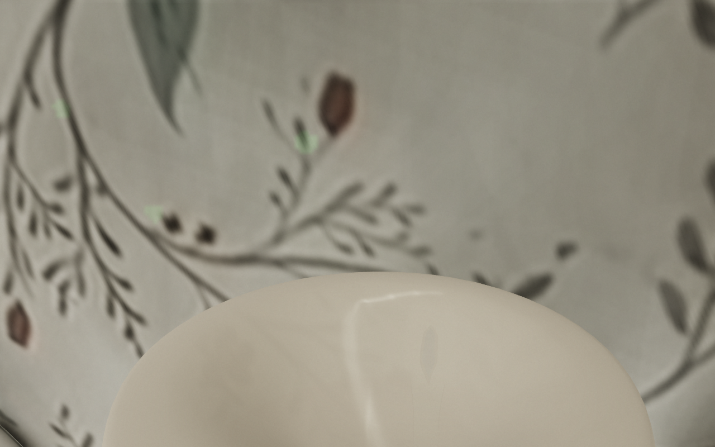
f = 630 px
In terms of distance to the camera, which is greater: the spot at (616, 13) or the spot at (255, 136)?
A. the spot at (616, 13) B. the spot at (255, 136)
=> B. the spot at (255, 136)
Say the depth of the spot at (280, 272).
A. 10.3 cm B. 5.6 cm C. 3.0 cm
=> A. 10.3 cm
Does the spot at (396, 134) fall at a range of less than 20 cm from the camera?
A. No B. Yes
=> B. Yes
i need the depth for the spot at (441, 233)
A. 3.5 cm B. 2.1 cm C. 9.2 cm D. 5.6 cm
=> C. 9.2 cm
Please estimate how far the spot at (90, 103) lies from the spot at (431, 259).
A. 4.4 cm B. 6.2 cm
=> B. 6.2 cm
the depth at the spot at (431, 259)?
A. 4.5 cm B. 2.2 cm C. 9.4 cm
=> C. 9.4 cm
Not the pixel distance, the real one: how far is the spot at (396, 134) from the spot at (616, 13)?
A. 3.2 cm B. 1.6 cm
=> A. 3.2 cm
